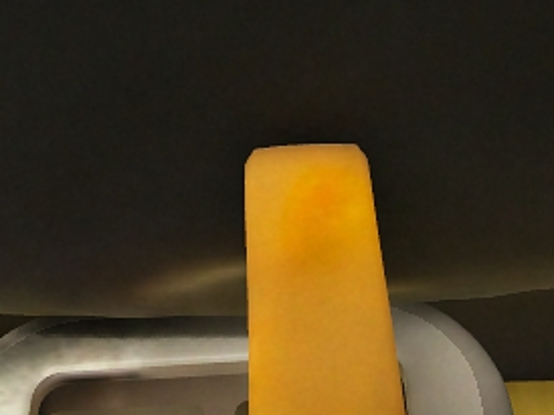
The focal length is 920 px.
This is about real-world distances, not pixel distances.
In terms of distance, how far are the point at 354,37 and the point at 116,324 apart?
0.376 ft

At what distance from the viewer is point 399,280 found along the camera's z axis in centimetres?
17.7

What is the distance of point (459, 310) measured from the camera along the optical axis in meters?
0.336

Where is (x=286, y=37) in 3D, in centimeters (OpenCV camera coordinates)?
(0.1, -2.1, 11.7)

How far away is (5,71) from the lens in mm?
135

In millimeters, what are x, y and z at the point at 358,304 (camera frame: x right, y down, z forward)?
(10, 12, 108)

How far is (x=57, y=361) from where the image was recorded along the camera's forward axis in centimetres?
20.5

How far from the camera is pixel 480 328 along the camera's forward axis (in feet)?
1.135

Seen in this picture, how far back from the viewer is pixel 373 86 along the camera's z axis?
0.407ft

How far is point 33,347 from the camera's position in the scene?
0.208 meters

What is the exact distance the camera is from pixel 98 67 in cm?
12.9

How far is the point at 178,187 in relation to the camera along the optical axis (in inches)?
5.70

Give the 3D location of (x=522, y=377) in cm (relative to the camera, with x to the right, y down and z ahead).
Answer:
(10.2, 7.1, 37.4)
